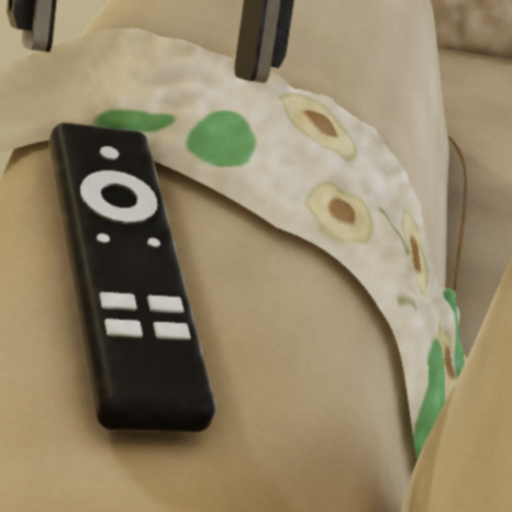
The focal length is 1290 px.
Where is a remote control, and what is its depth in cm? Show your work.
Pixel: (173, 379)
Edges: (73, 287), (181, 268)
Apparent span = sqrt((181 - 73)**2 + (287 - 268)**2) = 110 px
Real span ~ 4.2 cm
Depth = focal length * real span / apparent span = 1290 * 4.2 / 110 = 49.3 cm
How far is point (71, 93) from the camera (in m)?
0.579
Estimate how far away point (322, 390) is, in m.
0.521
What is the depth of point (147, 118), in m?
0.577
